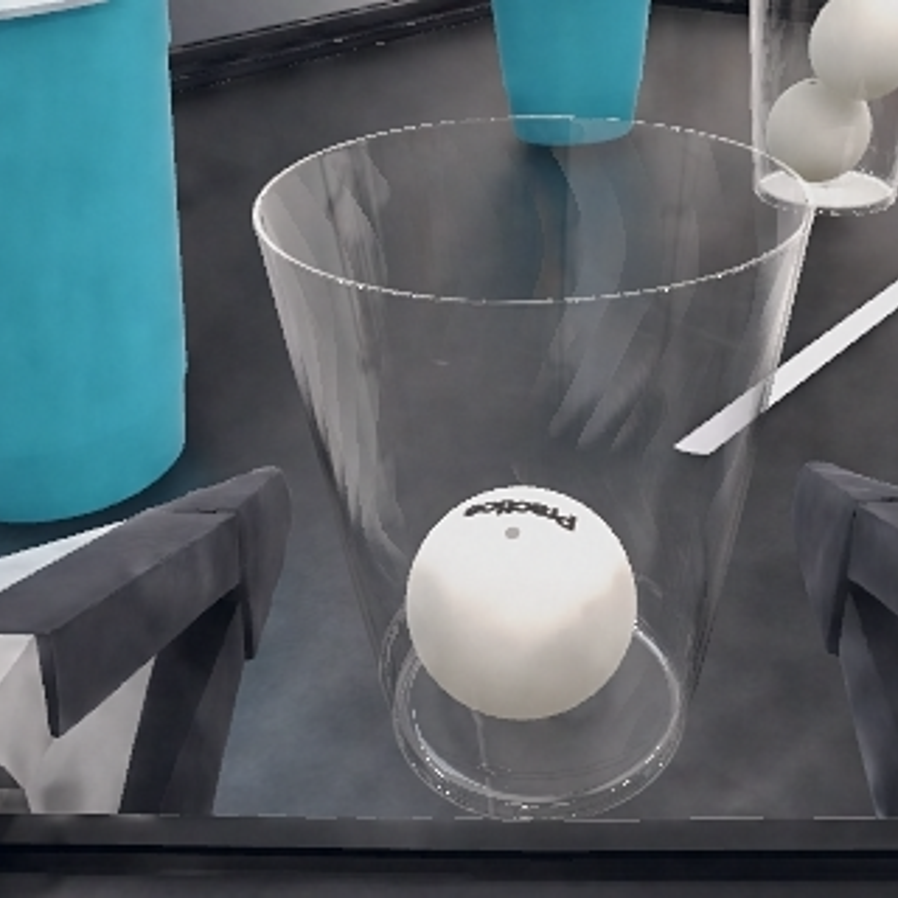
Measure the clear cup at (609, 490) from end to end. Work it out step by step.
Physical size ≈ 10.7 cm
Edges: (508, 118), (679, 743)
Size in pixels = √((679 − 508)² + (743 − 118)²) = 648 px
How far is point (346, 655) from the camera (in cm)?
21.2
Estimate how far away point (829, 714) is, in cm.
19.6
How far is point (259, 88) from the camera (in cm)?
59.2
